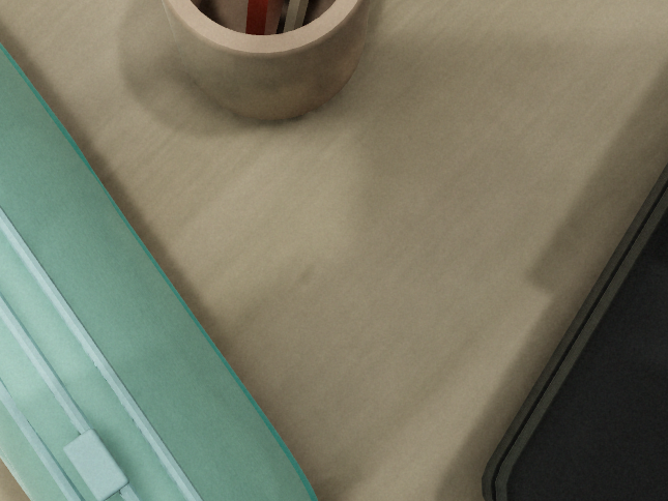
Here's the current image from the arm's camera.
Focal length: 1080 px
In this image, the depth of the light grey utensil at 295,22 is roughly 31 centimeters.
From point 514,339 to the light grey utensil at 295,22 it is 11 centimeters.
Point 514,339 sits 32 centimeters from the camera.
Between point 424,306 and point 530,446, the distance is 7 centimeters.
